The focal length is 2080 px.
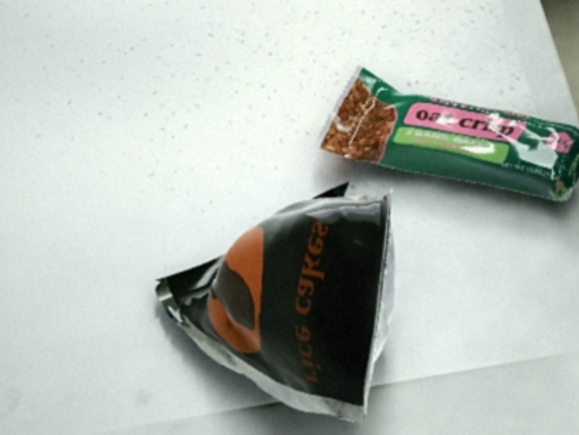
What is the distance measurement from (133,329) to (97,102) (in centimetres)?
16.4

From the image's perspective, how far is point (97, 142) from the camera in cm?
106.5

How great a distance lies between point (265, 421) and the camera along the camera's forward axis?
3.026 ft

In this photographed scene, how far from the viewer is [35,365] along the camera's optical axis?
3.154ft

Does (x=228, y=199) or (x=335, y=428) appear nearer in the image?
(x=335, y=428)

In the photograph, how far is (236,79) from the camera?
108.7 cm

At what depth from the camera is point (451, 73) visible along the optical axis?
1.072 metres

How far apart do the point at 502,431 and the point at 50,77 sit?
340 millimetres

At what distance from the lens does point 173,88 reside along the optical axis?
42.83 inches

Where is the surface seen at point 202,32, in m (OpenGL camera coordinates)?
(-0.047, 0.099, -1.117)

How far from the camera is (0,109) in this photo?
3.579 feet

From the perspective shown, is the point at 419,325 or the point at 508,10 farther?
the point at 508,10

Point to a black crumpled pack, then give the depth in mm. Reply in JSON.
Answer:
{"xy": [318, 286], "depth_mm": 887}

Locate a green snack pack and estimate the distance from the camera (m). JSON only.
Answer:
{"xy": [393, 142], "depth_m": 1.009}

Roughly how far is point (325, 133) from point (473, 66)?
0.328 ft

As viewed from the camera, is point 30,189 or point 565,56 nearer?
point 30,189

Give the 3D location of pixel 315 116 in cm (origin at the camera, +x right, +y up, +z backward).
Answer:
(1.3, 5.1, -106.0)

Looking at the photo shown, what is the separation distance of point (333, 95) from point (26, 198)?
165 mm

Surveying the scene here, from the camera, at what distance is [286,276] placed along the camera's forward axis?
901mm
